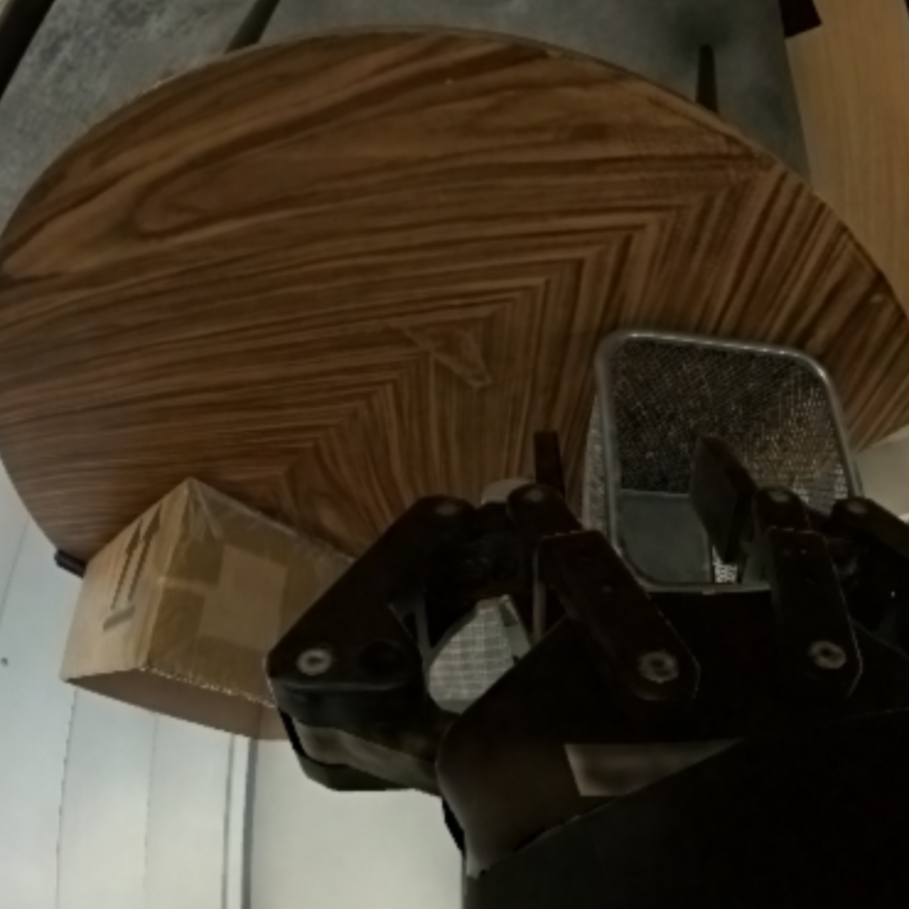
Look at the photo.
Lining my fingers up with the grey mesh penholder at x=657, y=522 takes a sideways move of 3.8 centimetres right.
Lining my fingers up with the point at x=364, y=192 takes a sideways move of 7.7 centimetres left.
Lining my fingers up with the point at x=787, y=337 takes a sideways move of 7.4 centimetres right.
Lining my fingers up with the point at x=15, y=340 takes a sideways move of 26.1 centimetres left.
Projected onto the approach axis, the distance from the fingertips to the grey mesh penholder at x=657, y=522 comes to 9.5 centimetres.
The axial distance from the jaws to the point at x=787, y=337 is 5.6 centimetres.
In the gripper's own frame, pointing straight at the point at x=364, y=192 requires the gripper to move up.
